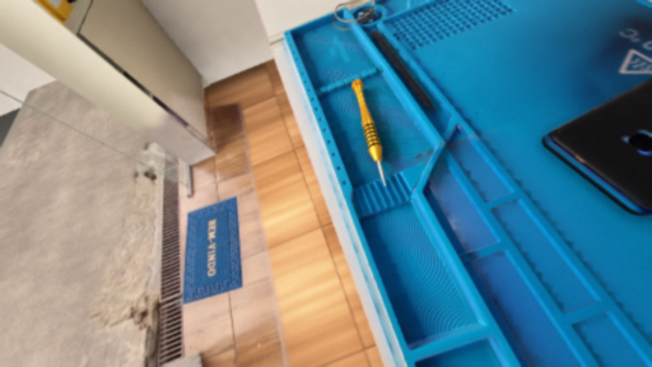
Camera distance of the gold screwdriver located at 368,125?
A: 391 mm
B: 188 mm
B
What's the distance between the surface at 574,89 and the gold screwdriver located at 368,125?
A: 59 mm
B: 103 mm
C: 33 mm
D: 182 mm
D
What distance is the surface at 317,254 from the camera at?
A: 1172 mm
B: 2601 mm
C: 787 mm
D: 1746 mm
A
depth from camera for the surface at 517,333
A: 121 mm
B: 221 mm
A
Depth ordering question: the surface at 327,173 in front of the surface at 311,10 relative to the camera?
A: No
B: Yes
B
